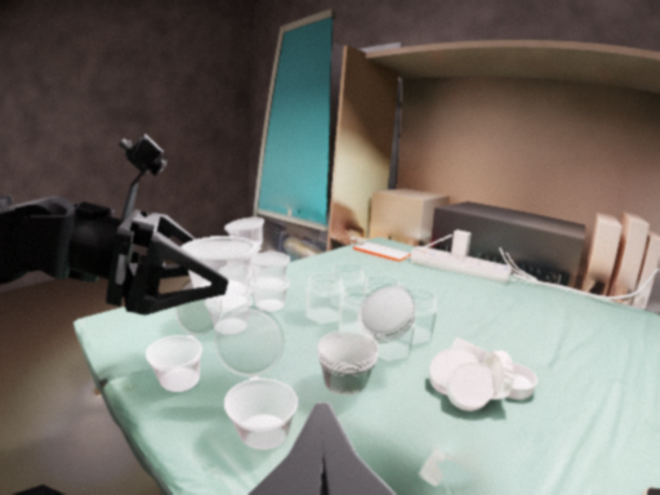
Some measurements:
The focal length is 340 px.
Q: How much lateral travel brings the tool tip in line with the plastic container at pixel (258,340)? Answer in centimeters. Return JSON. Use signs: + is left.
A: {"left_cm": 6.9}
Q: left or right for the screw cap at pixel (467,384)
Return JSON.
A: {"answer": "right"}
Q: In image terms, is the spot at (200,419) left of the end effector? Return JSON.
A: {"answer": true}
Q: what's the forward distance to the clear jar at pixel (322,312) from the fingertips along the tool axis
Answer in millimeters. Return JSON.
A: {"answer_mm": 386}
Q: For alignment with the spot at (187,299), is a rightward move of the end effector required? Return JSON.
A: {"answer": false}
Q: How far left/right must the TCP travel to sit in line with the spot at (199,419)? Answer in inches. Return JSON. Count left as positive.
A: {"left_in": 5.3}
